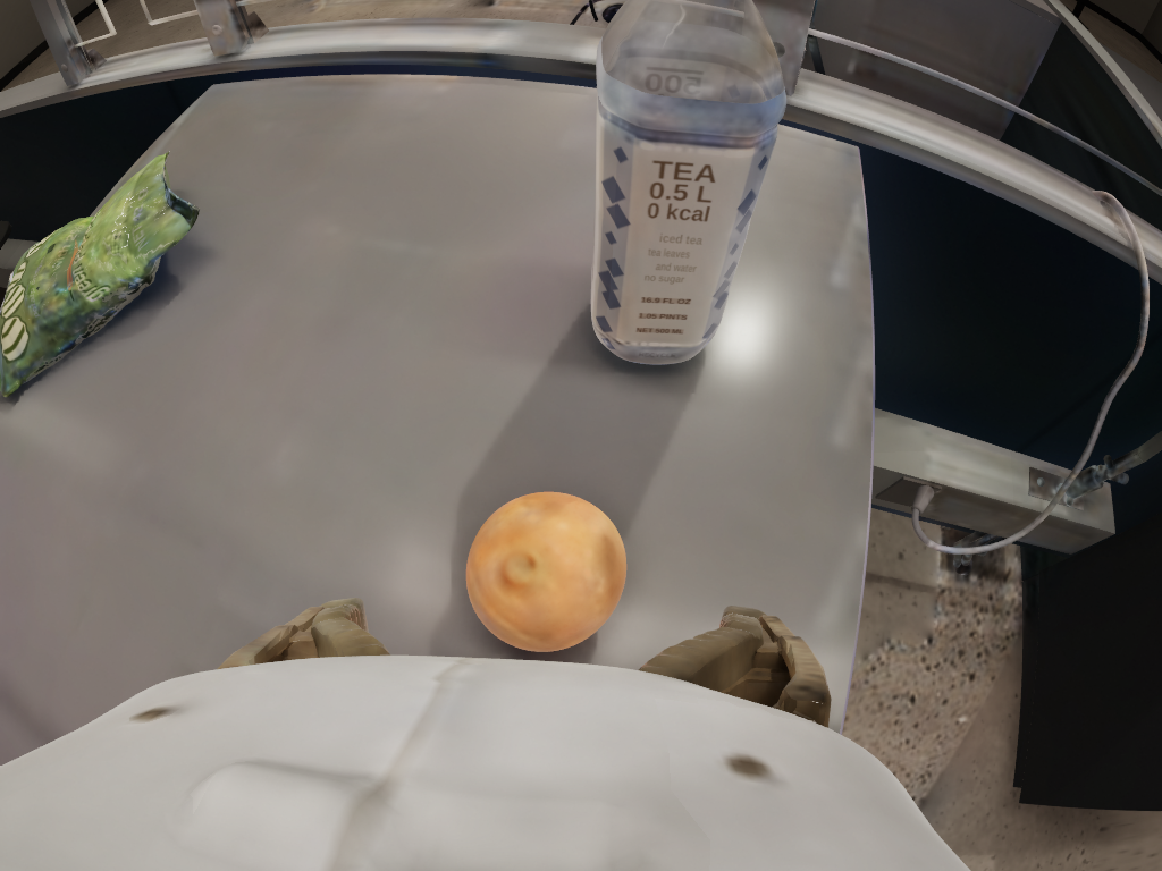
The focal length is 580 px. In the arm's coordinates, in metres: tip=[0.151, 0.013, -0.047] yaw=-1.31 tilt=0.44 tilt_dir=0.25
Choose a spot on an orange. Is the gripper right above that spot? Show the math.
Orange: at (558, 592)
Going straight down, the gripper lands at: (546, 647)
Error right in the picture ≈ 0.004 m
Error up in the picture ≈ 0.015 m
Picture right, in the arm's axes = (cos(yaw), sin(yaw)) = (cos(-1.31), sin(-1.31)) = (0.258, -0.966)
Picture up, in the arm's axes = (-sin(yaw), cos(yaw)) = (0.966, 0.258)
Move = error right · picture right + error up · picture up = 0.004 · (0.258, -0.966) + 0.015 · (0.966, 0.258) = (0.016, 0.000) m
Goal = tip + move = (0.151, 0.013) + (0.016, 0.000) = (0.167, 0.013) m
Length of the move = √(0.016² + 0.000²) = 0.016 m
Lined up (within 0.02 m)? 0.016 < 0.02, so yes
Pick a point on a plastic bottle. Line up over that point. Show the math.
Plastic bottle: at (661, 230)
Going straight down, the gripper lands at: (546, 647)
Error right in the picture ≈ 0.039 m
Error up in the picture ≈ 0.131 m
Picture right, in the arm's axes = (cos(yaw), sin(yaw)) = (cos(-1.31), sin(-1.31)) = (0.258, -0.966)
Picture up, in the arm's axes = (-sin(yaw), cos(yaw)) = (0.966, 0.258)
Move = error right · picture right + error up · picture up = 0.039 · (0.258, -0.966) + 0.131 · (0.966, 0.258) = (0.137, -0.004) m
Goal = tip + move = (0.151, 0.013) + (0.137, -0.004) = (0.288, 0.009) m
Length of the move = √(0.137² + (-0.004)²) = 0.137 m
Lined up to begin with (within 0.02 m)? 0.137 ≥ 0.02, so no
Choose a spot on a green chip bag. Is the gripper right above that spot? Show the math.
Green chip bag: at (64, 293)
Going straight down, the gripper lands at: (546, 647)
Error right in the picture ≈ -0.322 m
Error up in the picture ≈ 0.181 m
Picture right, in the arm's axes = (cos(yaw), sin(yaw)) = (cos(-1.31), sin(-1.31)) = (0.258, -0.966)
Picture up, in the arm's axes = (-sin(yaw), cos(yaw)) = (0.966, 0.258)
Move = error right · picture right + error up · picture up = -0.322 · (0.258, -0.966) + 0.181 · (0.966, 0.258) = (0.092, 0.358) m
Goal = tip + move = (0.151, 0.013) + (0.092, 0.358) = (0.243, 0.371) m
Length of the move = √(0.092² + 0.358²) = 0.370 m
Lined up (within 0.02 m)? 0.370 ≥ 0.02, so no
